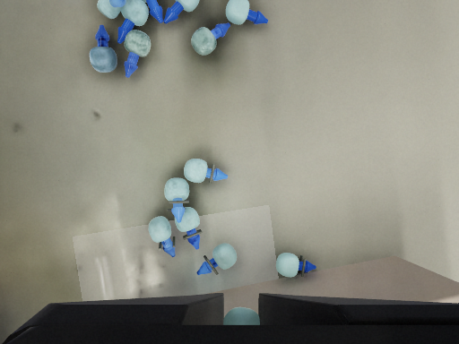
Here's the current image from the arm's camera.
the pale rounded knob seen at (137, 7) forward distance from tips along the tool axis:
6.1 centimetres
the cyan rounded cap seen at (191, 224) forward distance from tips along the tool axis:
6.4 centimetres
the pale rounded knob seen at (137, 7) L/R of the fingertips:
left
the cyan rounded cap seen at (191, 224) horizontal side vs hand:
left
